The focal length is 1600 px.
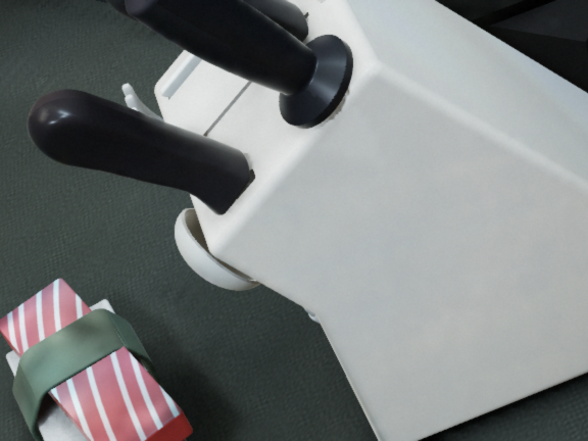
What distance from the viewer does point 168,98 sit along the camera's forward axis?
16.90 inches

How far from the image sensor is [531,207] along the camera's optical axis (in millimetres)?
406

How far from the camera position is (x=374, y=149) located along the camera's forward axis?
381mm

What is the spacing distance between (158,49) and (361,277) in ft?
0.806

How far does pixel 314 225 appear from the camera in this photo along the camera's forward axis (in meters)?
0.391

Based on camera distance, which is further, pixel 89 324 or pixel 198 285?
pixel 198 285

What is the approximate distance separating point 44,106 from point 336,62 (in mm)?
67

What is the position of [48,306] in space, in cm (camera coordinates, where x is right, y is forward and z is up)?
(-7.6, 49.4, -2.7)

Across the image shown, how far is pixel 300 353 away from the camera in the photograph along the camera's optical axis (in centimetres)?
49.7

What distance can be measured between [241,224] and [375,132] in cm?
3.9

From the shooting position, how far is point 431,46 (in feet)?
1.332

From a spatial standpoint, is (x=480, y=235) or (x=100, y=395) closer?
(x=480, y=235)

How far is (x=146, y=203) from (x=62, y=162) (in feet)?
0.662

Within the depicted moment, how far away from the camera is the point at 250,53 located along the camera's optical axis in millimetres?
357

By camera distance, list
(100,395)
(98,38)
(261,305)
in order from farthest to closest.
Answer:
(98,38)
(261,305)
(100,395)

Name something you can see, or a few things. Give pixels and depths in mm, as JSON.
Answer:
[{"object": "toy sharpening steel", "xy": [324, 59], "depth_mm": 369}, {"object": "toy knife", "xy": [139, 146], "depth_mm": 367}]

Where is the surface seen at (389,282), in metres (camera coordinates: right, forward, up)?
(0.024, 0.410, -0.016)

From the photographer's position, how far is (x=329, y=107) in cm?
36.7
